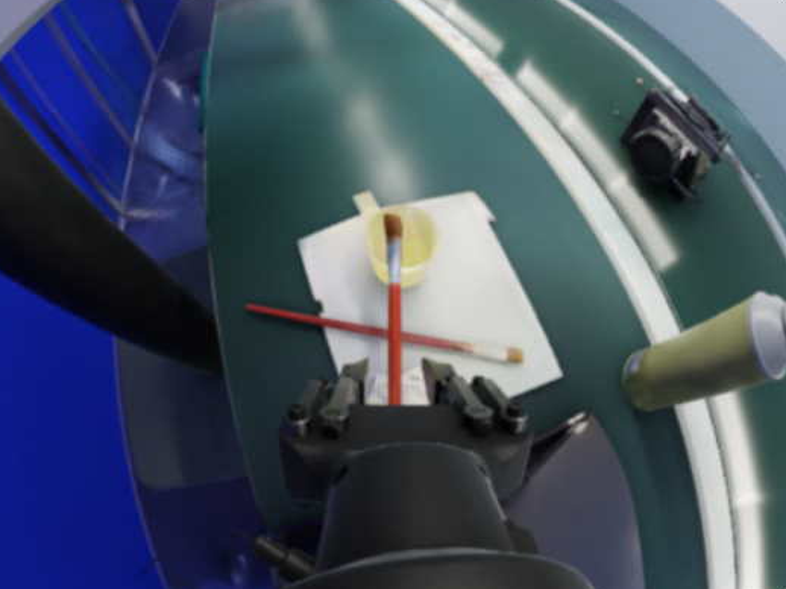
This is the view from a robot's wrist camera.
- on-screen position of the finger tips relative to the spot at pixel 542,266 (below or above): below
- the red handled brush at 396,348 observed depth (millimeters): 245
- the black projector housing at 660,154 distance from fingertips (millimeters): 398
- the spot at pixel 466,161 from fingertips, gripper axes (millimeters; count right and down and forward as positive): 90, -178, 174
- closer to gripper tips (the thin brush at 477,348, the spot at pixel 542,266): thin brush at 477,348
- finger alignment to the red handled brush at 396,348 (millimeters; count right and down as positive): 1, -5
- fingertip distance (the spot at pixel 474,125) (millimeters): 336
